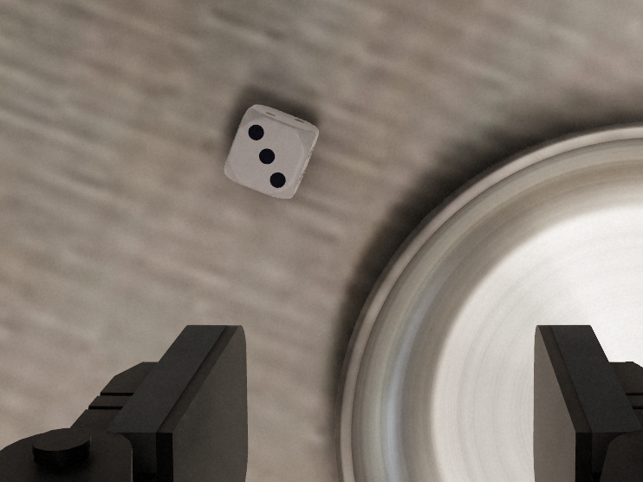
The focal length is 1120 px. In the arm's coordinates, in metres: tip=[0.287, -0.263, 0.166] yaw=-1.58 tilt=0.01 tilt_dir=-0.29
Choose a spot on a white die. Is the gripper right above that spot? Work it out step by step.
White die: at (263, 152)
Where the gripper would land: (408, 219)
Error right in the picture ≈ -0.030 m
Error up in the picture ≈ 0.018 m
Picture right, in the arm's axes = (cos(yaw), sin(yaw)) = (cos(-1.58), sin(-1.58)) = (-0.009, -1.000)
Picture up, in the arm's axes = (-sin(yaw), cos(yaw)) = (1.000, -0.009)
Move = error right × picture right + error up × picture up = -0.030 × (-0.009, -1.000) + 0.018 × (1.000, -0.009) = (0.018, 0.030) m
Target = tip + move = (0.287, -0.263) + (0.018, 0.030) = (0.305, -0.233) m
Length of the move = √(0.018² + 0.030²) = 0.035 m
Lined up (within 0.02 m)? 0.035 ≥ 0.02, so no
